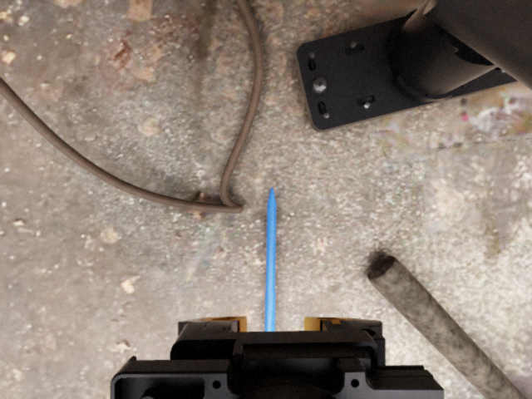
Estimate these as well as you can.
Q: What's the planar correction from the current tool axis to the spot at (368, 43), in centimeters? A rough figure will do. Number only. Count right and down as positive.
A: 7, -21
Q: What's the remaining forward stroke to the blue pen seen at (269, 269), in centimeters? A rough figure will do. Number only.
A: 6
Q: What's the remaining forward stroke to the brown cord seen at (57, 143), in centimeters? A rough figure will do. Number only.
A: 2
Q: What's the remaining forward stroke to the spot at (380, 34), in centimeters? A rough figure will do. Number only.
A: 3
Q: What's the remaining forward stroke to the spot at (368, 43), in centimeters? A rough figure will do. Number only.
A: 3
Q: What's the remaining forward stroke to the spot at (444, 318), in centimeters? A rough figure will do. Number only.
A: 4
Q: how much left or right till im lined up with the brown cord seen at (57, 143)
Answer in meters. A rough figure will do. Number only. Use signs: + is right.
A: -0.16
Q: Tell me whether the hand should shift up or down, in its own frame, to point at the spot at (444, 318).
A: down
